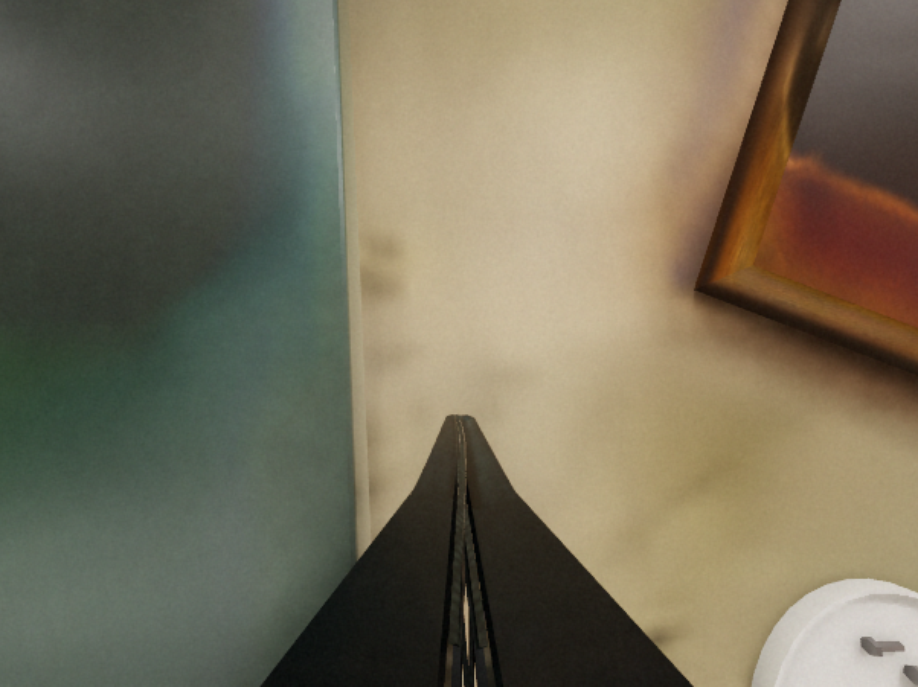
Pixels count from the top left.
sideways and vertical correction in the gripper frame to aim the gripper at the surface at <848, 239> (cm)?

right 13.9, up 3.6

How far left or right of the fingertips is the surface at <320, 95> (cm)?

left 3.1

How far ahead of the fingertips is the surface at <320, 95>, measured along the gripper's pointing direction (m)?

0.025

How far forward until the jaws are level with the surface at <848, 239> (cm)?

5.8

